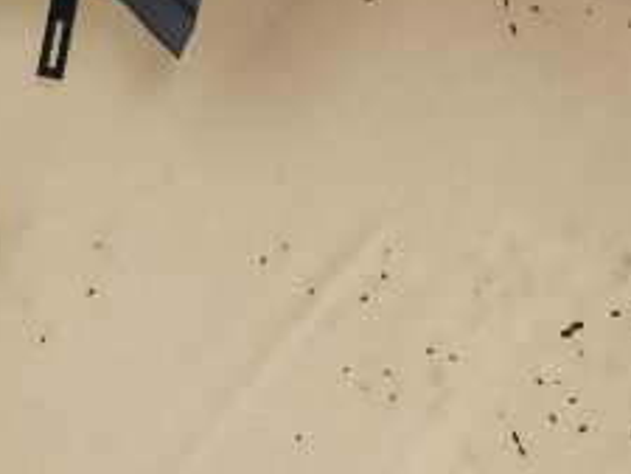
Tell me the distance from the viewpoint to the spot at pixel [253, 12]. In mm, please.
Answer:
262 mm
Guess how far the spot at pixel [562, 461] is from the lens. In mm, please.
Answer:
256 mm
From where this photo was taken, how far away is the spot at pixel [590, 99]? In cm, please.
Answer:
27.9 cm
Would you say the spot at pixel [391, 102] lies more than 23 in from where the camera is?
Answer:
nope
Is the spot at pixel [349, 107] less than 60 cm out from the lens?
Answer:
yep
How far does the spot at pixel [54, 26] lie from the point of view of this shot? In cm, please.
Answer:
24.2 cm
